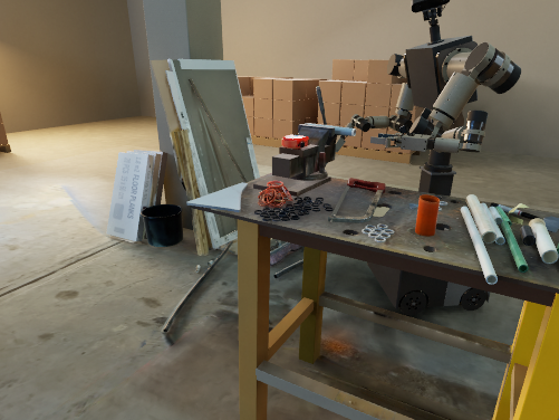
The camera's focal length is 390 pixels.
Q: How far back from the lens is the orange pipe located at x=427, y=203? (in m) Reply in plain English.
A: The distance from the camera to the orange pipe located at x=427, y=203 is 0.92 meters.
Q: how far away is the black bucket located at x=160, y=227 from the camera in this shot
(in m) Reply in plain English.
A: From the look of it, the black bucket located at x=160, y=227 is 2.69 meters from the camera.
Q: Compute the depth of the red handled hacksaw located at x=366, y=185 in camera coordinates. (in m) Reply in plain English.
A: Relative to the camera, the red handled hacksaw located at x=366, y=185 sits at a depth of 1.33 meters.
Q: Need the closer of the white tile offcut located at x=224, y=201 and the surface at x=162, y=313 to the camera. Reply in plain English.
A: Comparing the white tile offcut located at x=224, y=201 and the surface at x=162, y=313, the smaller distance from the camera belongs to the white tile offcut located at x=224, y=201.
